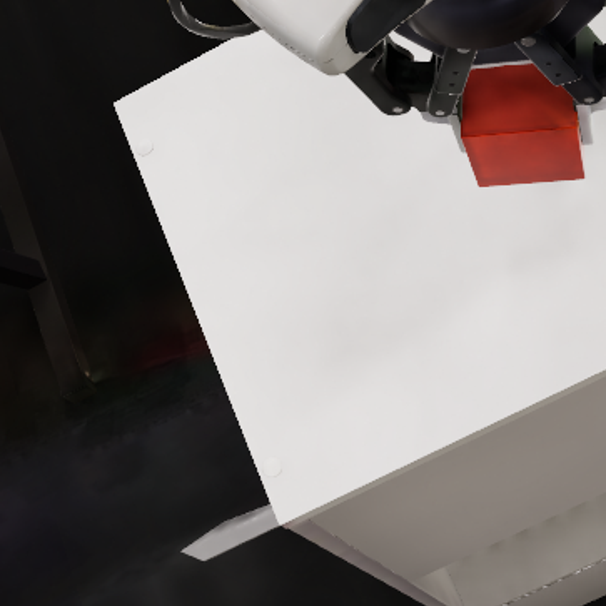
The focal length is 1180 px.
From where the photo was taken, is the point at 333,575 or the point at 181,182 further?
the point at 333,575

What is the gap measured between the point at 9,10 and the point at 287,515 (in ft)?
5.266

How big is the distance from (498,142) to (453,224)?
0.423 ft

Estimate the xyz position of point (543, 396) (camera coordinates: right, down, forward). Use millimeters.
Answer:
(125, 49, 609)

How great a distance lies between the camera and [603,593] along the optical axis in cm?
140.3

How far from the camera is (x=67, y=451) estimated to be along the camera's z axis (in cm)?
170.9

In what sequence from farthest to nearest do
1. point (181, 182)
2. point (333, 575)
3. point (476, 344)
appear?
point (333, 575)
point (181, 182)
point (476, 344)

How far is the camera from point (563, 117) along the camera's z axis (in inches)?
20.40

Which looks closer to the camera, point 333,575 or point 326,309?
point 326,309

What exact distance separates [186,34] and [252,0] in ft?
5.171

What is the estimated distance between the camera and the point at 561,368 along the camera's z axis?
612mm

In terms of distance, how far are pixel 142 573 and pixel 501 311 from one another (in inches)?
43.15

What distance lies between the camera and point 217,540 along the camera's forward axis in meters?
1.591

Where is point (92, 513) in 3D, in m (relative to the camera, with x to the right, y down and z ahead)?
(-0.299, 0.299, 1.664)

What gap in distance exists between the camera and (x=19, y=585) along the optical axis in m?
1.658

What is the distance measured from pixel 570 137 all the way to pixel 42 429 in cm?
133.5

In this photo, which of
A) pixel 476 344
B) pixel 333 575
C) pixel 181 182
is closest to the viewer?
pixel 476 344

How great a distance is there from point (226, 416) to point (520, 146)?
3.822 feet

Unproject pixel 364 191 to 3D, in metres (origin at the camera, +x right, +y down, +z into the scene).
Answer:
(0.035, -0.064, 0.680)

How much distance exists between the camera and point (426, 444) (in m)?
0.618

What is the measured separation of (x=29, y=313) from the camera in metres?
1.810

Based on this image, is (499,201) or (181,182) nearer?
(499,201)

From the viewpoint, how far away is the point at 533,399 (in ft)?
2.002
